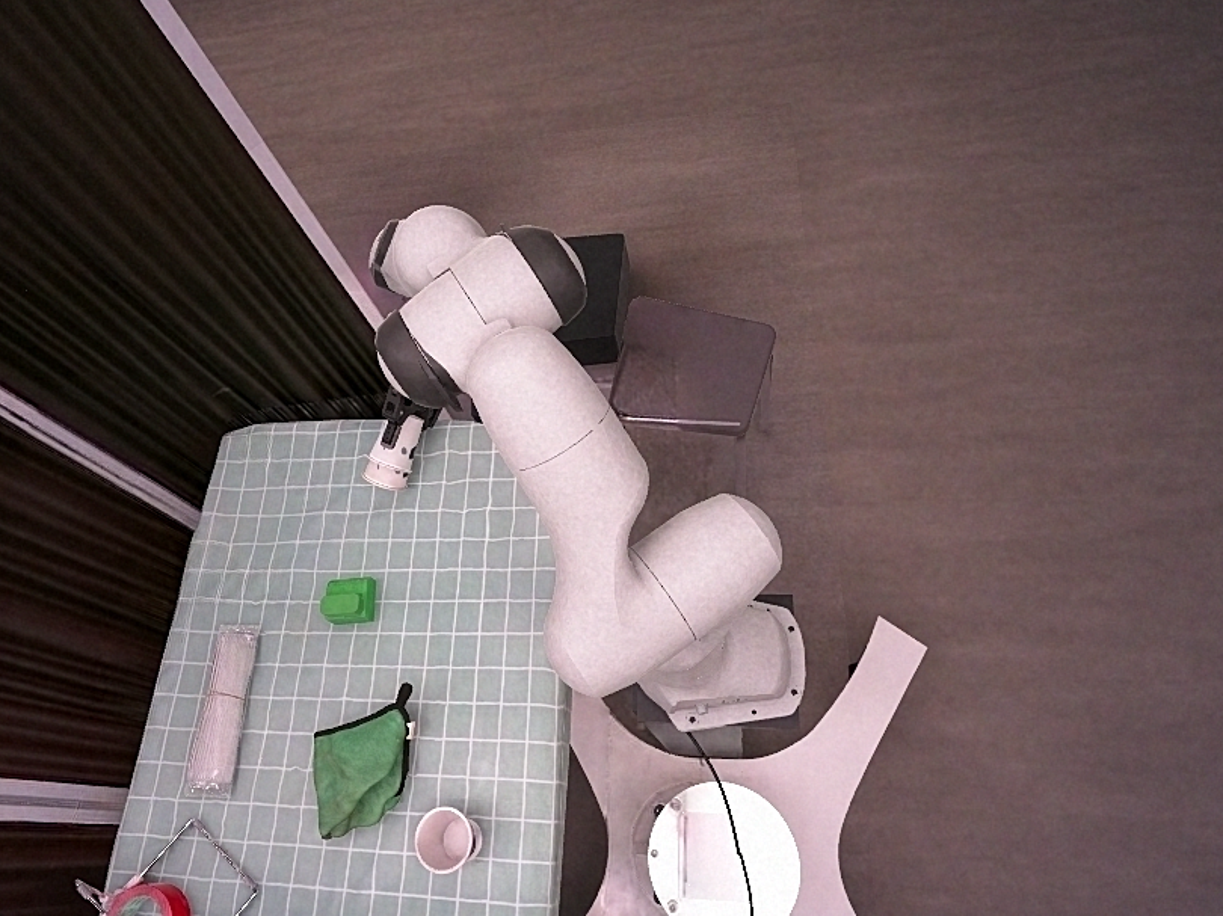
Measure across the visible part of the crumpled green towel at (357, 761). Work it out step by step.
Physical size ≈ 13.5 cm
Endpoints: (312, 765), (409, 757)
Apparent size = sqrt((409 - 312)^2 + (765 - 757)^2) = 97 px
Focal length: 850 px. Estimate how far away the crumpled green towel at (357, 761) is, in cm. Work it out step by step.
Distance from the camera = focal length * physical size / apparent size = 850 * 13.5 / 97 = 118.3 cm
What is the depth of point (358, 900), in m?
1.110
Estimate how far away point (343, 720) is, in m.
1.217
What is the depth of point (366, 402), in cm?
188.6
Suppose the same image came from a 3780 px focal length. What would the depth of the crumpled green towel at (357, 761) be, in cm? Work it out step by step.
Distance from the camera = focal length * physical size / apparent size = 3780 * 13.5 / 97 = 526.1 cm
